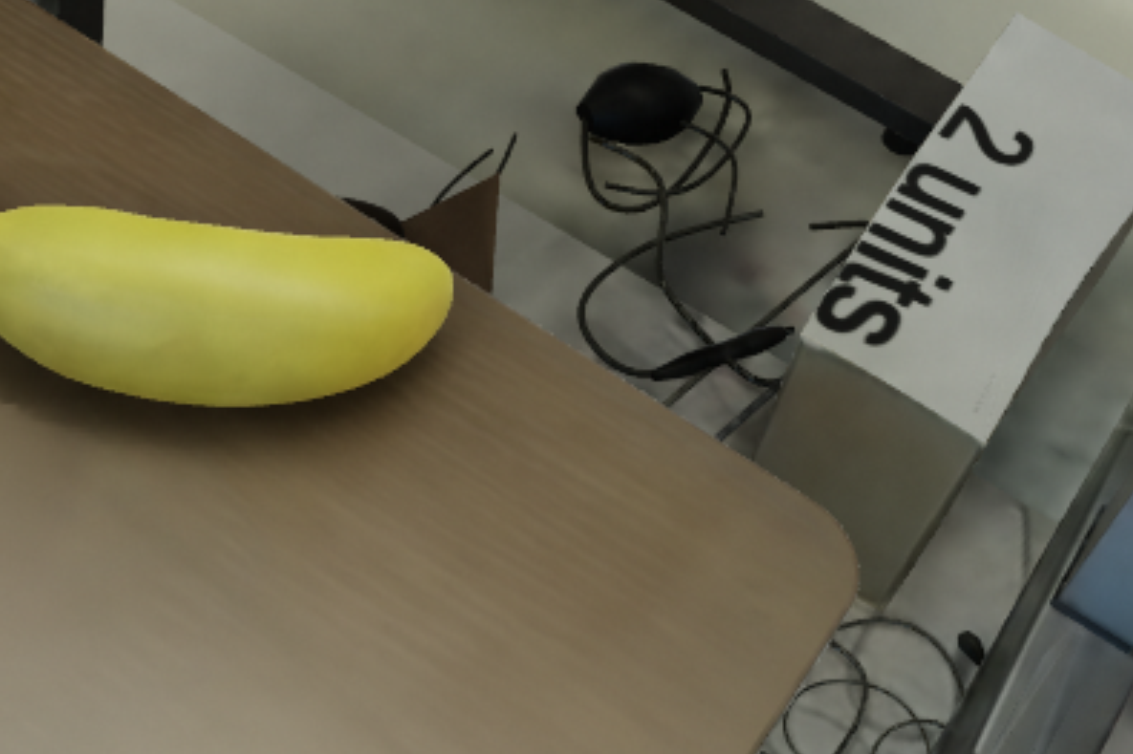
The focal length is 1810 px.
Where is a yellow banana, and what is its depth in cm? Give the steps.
Pixel: (96, 293)
Endpoints: (155, 397), (180, 221)
Apparent span = √((180 - 155)² + (397 - 221)²) = 178 px
True span ≈ 3.1 cm
Depth = focal length · true span / apparent span = 1810 · 3.1 / 178 = 31.5 cm
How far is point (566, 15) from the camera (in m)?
1.55
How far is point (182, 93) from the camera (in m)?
1.36
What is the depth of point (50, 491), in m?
0.31
